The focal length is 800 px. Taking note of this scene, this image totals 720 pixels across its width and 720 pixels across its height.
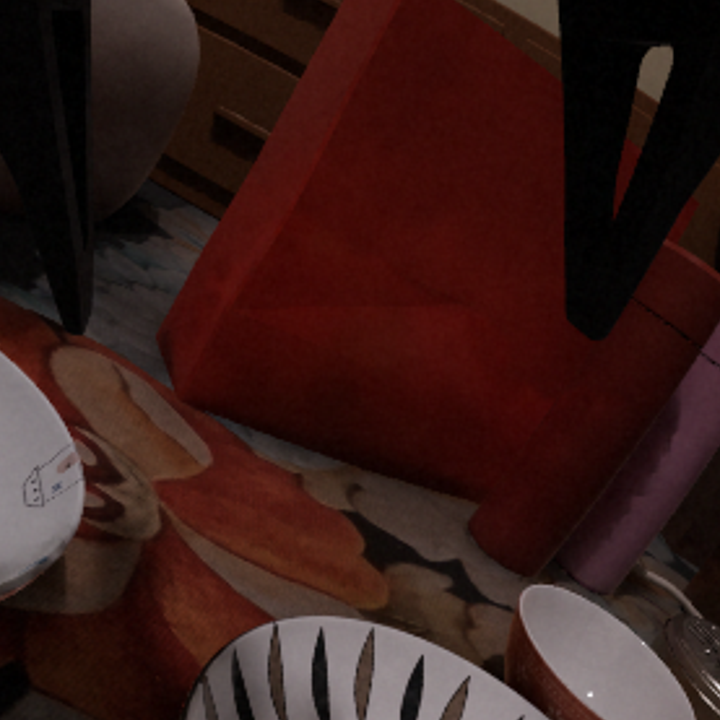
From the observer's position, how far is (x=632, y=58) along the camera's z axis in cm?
16.3

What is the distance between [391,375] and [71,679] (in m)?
0.308

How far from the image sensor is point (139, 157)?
2.158ft

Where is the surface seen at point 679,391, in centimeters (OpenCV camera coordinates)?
(22.6, 2.5, 53.5)

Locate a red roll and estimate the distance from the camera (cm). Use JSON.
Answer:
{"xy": [625, 393], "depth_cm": 47.5}

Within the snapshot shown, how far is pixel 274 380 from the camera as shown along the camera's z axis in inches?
18.50

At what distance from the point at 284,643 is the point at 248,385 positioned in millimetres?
219

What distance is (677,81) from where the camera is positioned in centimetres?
12.7

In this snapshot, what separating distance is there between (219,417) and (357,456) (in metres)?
0.100

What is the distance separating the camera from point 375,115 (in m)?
0.413

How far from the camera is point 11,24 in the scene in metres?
0.095

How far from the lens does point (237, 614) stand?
31.0 centimetres

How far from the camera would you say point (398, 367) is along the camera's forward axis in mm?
499

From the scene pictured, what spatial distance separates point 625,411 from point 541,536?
9.5 cm

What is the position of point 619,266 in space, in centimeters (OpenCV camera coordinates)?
(5.0, -1.7, 14.7)
